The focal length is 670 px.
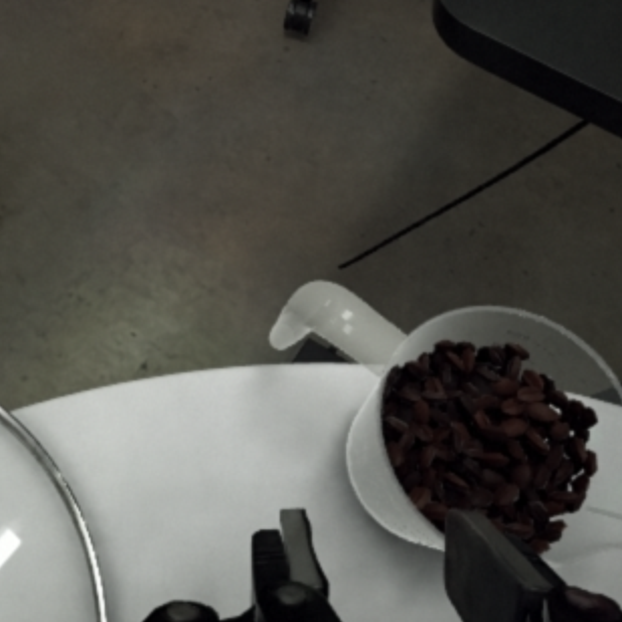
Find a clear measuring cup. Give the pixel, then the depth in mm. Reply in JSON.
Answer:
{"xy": [616, 502], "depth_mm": 232}

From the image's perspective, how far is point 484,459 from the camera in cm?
24.2

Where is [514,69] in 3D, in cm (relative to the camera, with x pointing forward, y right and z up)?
(25.2, 6.8, 8.7)

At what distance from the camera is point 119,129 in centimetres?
110.3

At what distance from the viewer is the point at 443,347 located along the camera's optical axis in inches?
9.92

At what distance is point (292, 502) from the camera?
28.5 cm

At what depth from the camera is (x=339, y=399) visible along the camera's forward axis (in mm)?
302

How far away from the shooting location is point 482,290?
3.641 ft

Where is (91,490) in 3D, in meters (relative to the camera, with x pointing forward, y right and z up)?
(0.272, -0.095, -0.075)

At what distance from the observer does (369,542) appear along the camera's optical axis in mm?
285

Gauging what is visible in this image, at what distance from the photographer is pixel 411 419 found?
24.3 cm
